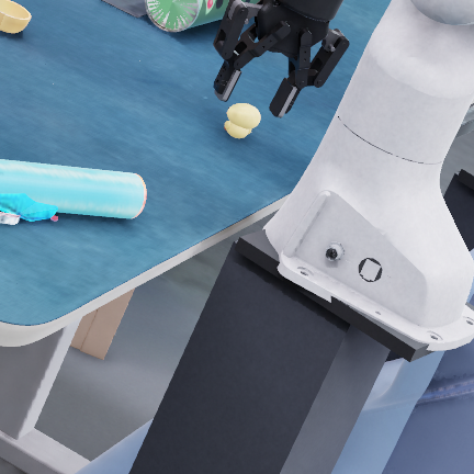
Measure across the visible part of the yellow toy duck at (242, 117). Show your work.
True size ≈ 3.7 cm
Opposite edges: (228, 133), (252, 106)
Apparent size = √((252 - 228)² + (133 - 106)²) = 36 px
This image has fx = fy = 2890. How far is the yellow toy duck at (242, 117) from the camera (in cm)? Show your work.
Distance = focal length × true size / apparent size = 2890 × 3.7 / 36 = 297.0 cm
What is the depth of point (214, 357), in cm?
273.4
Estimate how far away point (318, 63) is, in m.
2.96
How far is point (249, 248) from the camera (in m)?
2.68
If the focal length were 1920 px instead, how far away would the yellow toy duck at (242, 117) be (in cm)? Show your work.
Distance = focal length × true size / apparent size = 1920 × 3.7 / 36 = 197.3 cm
